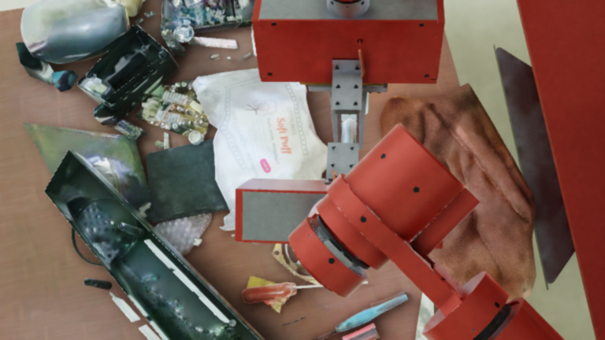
Query: Camera-to-blue screwdriver @ (361, 317) range? Tell me briefly.
Result: About 32.2 inches.
Query: please estimate depth for the point at (160, 202)
Tell me briefly.
Result: I'd say 34.8 inches.
Query: What distance separates the circuit board @ (179, 112) from the camera? Tell me briefly.
Result: The depth is 36.2 inches.
Query: Which is more close to camera, the black open box @ (112, 76) or the point at (551, 112)? Tell me briefly.
Result: The point at (551, 112), it seems.
Query: What's the range from the camera to the black plastic housing @ (147, 255)? Tell me briefly.
Result: That's 33.8 inches.
Query: How far off is the blue screwdriver @ (361, 317) from the circuit board @ (179, 112)? Tell me briefly.
Result: They're about 13.6 inches apart.
Query: distance from camera to the point at (95, 221)? Tell me briefly.
Result: 34.6 inches.
Query: Estimate the distance between the camera and the point at (172, 170). Tell me briefly.
Result: About 35.2 inches.
